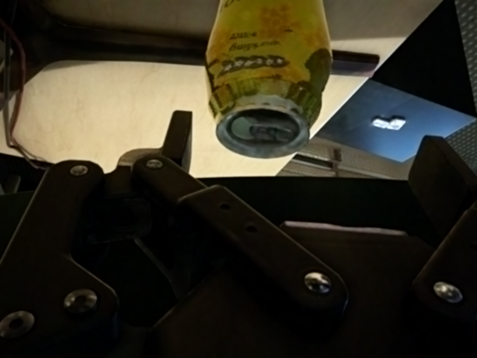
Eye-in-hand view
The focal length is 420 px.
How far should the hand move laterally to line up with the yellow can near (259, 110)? Left 0.6 in.
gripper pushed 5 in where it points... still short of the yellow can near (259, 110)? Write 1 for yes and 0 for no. 0
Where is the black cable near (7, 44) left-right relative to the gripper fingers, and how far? Left 8.1 in.
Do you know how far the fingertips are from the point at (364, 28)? Roughly 7.6 in.
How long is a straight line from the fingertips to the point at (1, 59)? Roughly 13.2 in.
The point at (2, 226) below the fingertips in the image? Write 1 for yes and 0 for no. 1.
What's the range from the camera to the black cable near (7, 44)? Roughly 13.0 in.
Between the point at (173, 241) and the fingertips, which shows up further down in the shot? The point at (173, 241).
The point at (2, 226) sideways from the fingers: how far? Left 7.8 in.
